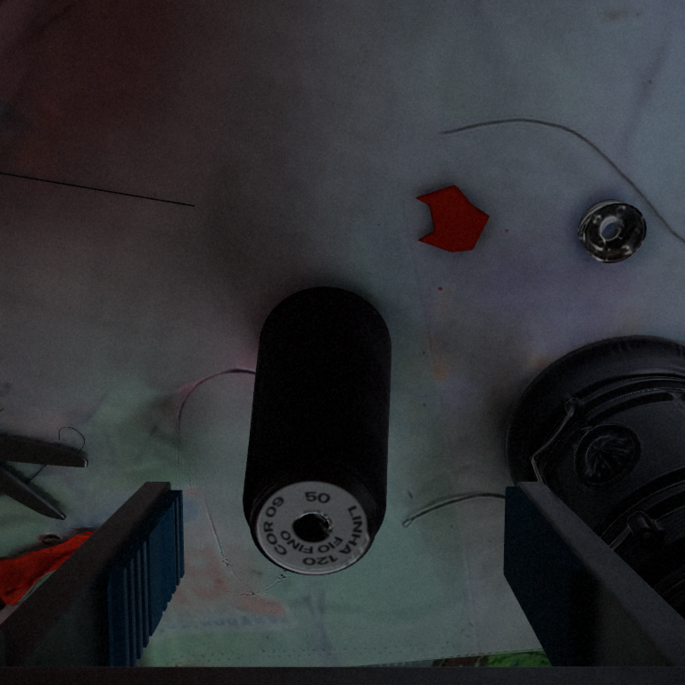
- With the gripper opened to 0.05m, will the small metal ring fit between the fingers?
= Yes
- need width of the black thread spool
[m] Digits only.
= 0.040
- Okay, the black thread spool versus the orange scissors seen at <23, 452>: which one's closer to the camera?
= black thread spool
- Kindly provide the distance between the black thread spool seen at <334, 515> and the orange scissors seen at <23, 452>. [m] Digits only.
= 0.181
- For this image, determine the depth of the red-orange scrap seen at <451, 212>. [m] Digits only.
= 0.255
